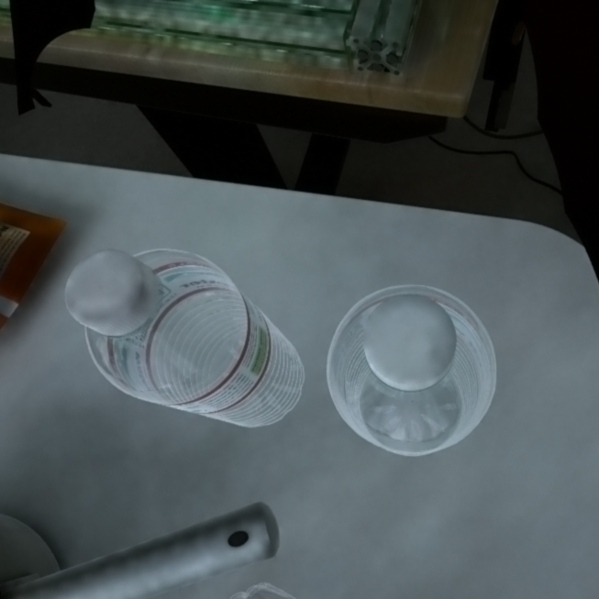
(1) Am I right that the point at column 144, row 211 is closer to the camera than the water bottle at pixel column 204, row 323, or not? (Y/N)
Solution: N.
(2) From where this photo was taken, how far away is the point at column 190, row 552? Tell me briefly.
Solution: Roughly 234 millimetres from the viewpoint.
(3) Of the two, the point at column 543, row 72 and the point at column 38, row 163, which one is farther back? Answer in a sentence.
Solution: That would be the point at column 38, row 163.
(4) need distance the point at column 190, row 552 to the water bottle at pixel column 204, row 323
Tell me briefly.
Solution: approx 108 millimetres
